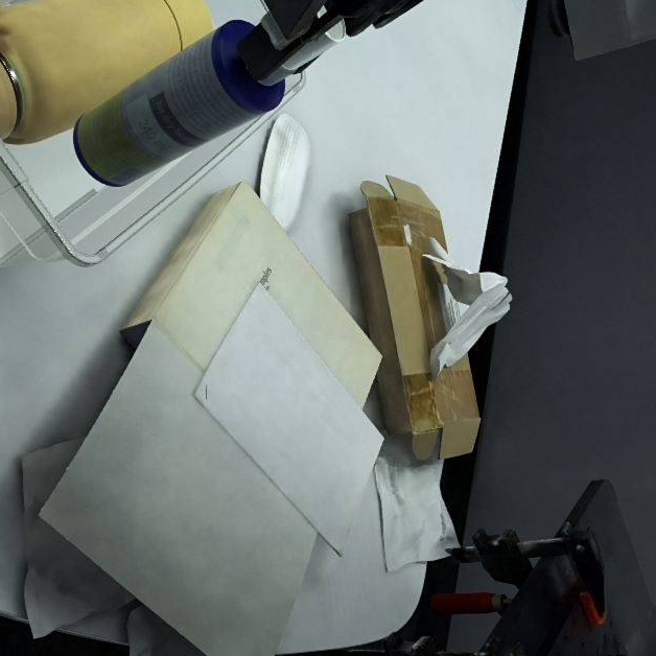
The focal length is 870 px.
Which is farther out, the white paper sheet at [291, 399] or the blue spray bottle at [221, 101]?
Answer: The white paper sheet is further away.
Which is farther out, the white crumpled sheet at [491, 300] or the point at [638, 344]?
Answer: The point at [638, 344] is further away.
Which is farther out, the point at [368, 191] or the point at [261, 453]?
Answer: The point at [368, 191] is further away.
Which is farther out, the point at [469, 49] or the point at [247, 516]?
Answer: The point at [469, 49] is further away.
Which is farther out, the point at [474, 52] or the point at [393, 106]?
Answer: The point at [474, 52] is further away.
